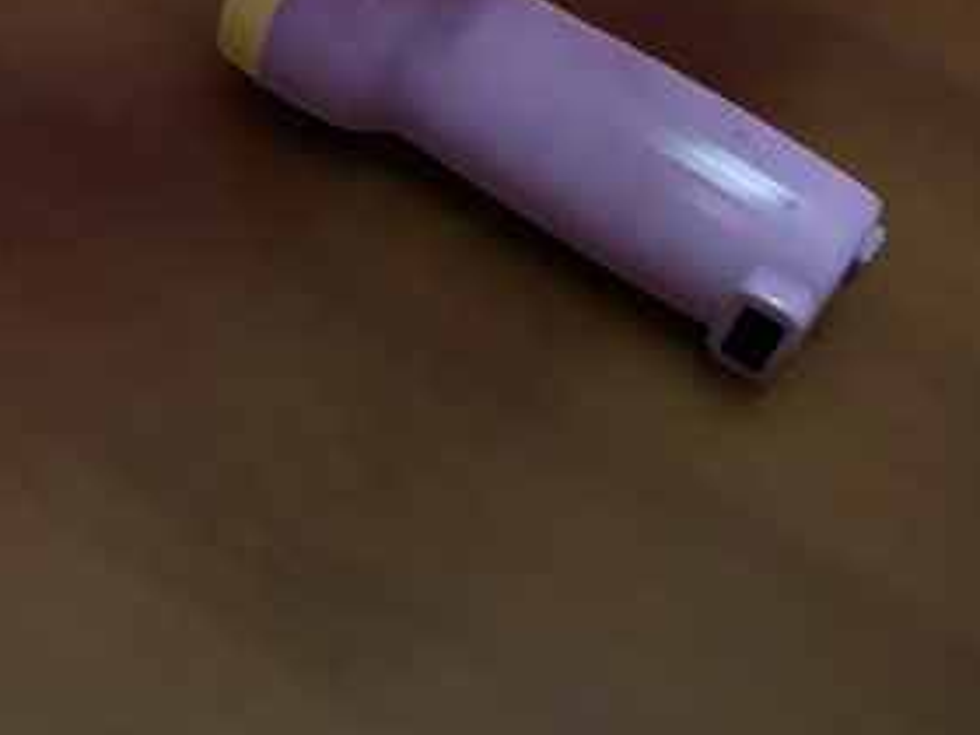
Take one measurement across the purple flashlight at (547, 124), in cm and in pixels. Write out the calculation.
Actual size ≈ 3.6 cm
Edges: (501, 202), (604, 31)
Size in pixels = √((604 − 501)² + (202 − 31)²) = 200 px
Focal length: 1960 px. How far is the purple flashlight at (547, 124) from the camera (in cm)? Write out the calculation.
Depth = focal length × actual size / size in pixels = 1960 × 3.6 / 200 = 35.3 cm
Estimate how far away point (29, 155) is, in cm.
35.9
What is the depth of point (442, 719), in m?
0.287
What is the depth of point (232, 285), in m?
0.343
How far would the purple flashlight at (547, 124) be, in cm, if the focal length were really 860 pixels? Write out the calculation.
Depth = focal length × actual size / size in pixels = 860 × 3.6 / 200 = 15.5 cm
